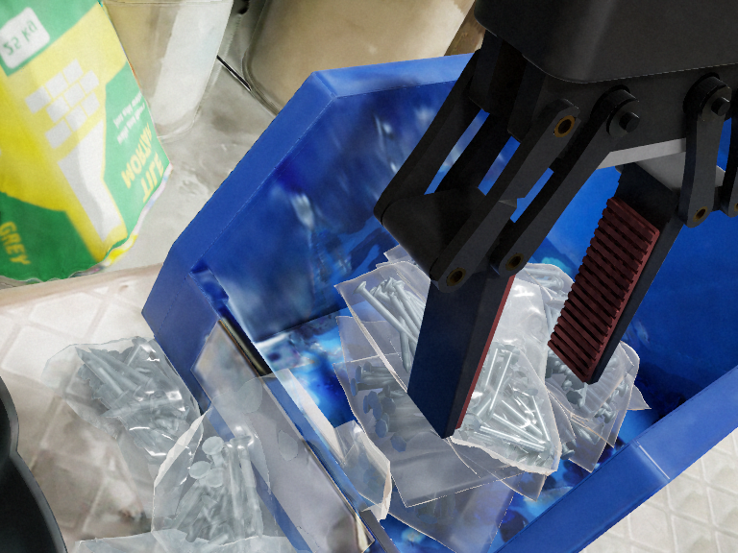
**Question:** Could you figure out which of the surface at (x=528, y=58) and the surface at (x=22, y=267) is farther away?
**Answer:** The surface at (x=22, y=267) sits farther back.

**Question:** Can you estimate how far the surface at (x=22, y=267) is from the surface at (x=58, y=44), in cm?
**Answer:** The distance is about 38.1 cm.

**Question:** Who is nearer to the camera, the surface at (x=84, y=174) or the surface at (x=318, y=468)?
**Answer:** The surface at (x=318, y=468) is the nearer one.

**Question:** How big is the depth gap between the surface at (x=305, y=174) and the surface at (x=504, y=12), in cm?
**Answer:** About 8.1 cm further away.

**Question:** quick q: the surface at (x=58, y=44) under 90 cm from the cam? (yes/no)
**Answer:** No.

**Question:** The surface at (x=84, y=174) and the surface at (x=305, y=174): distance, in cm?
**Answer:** Best guess: 126.2 cm.

